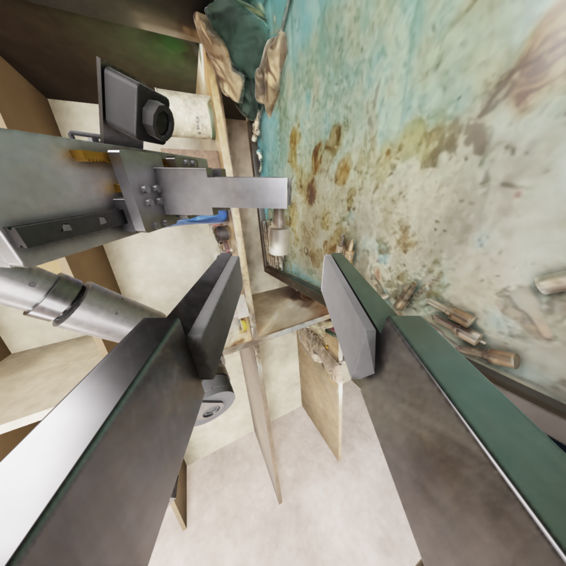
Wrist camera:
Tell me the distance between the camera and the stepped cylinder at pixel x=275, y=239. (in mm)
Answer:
121mm
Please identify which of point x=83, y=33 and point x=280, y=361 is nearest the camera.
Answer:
point x=83, y=33
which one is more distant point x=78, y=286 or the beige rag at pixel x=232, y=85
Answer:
the beige rag at pixel x=232, y=85
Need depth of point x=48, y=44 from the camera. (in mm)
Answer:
481mm
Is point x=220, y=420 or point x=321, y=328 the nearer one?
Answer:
point x=321, y=328
